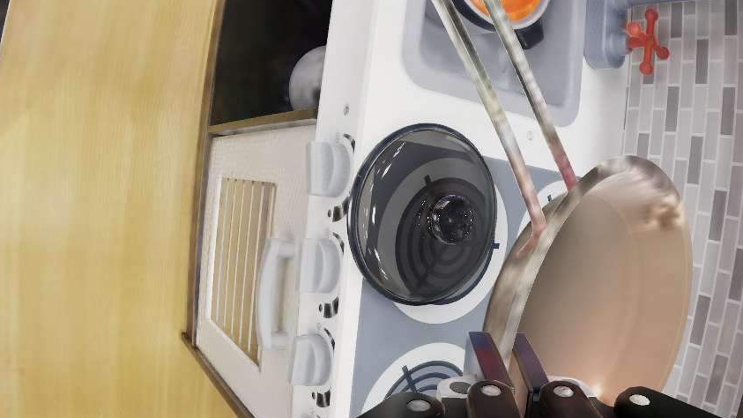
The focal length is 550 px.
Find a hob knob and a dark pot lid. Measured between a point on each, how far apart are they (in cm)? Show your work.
Hob knob: at (328, 162), depth ≈ 37.5 cm
Dark pot lid: at (403, 181), depth ≈ 32.9 cm
Gap across the image ≈ 5.6 cm
Depth gap = 37.5 − 32.9 = 4.6 cm
Straight-line distance = √(gap across the image² + depth gap²) = √(5.6² + 4.6²) = 7.2 cm
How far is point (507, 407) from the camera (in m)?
0.117
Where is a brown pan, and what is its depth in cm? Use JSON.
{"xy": [595, 280], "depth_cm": 21.7}
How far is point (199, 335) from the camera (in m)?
0.717
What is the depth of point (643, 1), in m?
0.383
